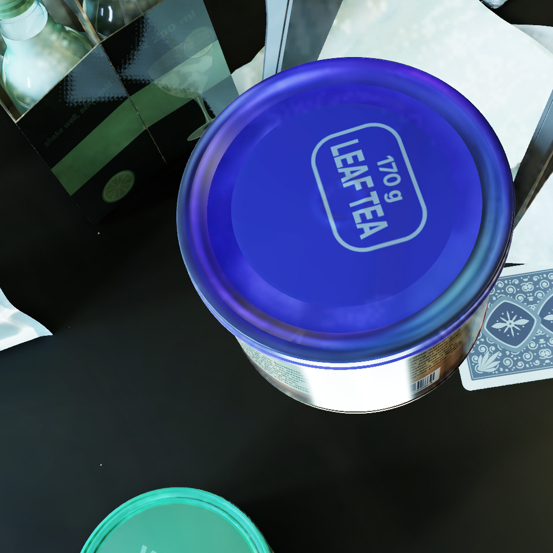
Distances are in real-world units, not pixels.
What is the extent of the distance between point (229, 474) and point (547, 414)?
0.160 metres

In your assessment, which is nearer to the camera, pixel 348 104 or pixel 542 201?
pixel 348 104

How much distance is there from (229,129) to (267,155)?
1.4 cm

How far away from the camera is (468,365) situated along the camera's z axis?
17.35 inches

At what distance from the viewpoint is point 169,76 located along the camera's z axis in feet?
1.486

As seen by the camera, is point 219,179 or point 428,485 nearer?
point 219,179

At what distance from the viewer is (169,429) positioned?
1.467 feet

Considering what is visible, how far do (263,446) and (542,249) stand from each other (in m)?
0.180

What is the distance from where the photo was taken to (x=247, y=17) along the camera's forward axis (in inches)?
21.62

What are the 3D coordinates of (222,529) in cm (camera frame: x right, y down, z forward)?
(-2.2, 10.5, 36.2)

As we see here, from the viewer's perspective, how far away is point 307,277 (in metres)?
0.220

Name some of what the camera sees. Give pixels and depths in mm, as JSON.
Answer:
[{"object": "blue lidded container", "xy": [281, 189], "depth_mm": 230}]

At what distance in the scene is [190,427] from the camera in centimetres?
44.6

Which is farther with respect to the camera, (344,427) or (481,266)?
(344,427)

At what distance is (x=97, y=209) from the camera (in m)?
0.489

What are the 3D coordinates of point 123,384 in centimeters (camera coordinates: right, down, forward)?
(-8.1, 5.7, 46.0)

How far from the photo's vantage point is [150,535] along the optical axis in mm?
365

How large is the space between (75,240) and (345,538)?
0.223m
